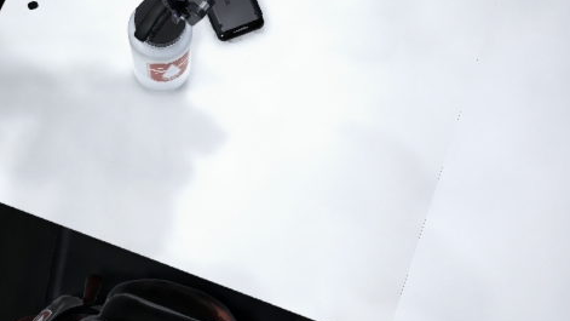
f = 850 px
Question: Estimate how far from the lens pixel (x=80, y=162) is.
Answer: 134 centimeters

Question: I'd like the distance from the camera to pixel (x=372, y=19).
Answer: 144 centimeters

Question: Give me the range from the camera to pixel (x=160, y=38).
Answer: 114 centimeters

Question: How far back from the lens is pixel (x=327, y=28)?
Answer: 142 centimeters

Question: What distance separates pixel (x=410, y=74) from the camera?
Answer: 143 centimeters

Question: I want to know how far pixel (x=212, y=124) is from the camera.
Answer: 137 centimeters

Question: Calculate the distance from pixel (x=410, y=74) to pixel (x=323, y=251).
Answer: 34 centimeters

